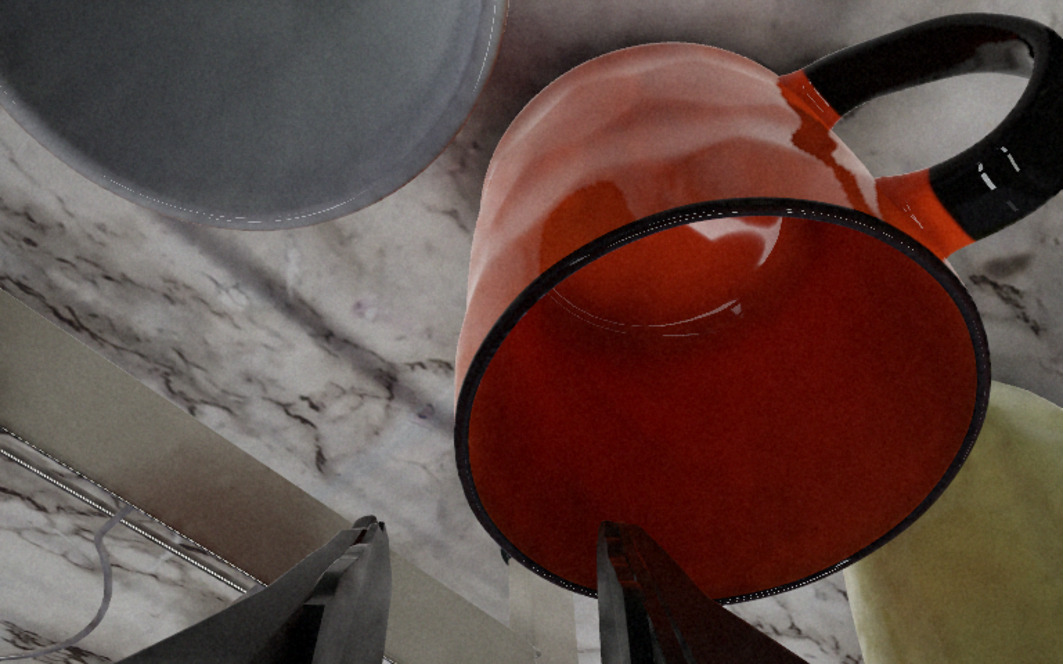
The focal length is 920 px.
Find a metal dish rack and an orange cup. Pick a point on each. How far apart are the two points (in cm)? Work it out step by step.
Metal dish rack: at (76, 425), depth: about 17.3 cm
Orange cup: at (761, 439), depth: about 20.6 cm
Gap across the image: about 13.7 cm
Depth gap = 20.6 - 17.3 = 3.3 cm
Distance = sqrt(gap across the image^2 + depth gap^2) = sqrt(13.7^2 + 3.3^2) = 14.1 cm
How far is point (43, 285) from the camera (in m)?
0.235
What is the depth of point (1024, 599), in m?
0.184
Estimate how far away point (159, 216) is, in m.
0.224
